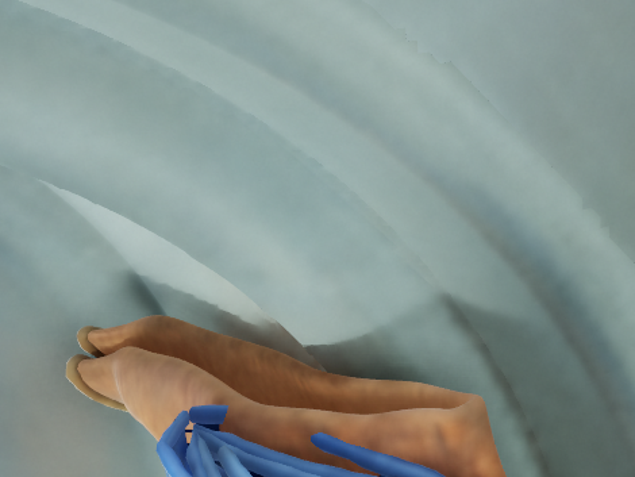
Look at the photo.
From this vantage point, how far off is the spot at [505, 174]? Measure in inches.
4.8 in
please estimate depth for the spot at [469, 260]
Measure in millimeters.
139 mm
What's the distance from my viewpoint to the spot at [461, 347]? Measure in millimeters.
158 mm
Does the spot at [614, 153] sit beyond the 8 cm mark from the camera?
Yes
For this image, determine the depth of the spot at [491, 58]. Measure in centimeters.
11.7 cm
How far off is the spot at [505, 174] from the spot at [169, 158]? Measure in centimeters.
3.7 cm
